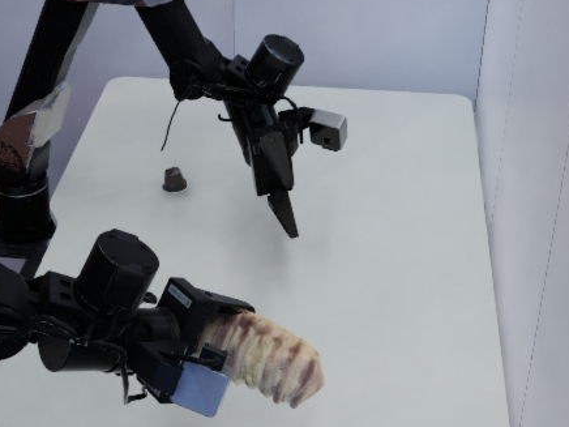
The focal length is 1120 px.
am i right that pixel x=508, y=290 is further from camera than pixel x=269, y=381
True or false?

true

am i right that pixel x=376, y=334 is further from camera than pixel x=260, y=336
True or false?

true

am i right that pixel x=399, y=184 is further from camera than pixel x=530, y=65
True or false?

true

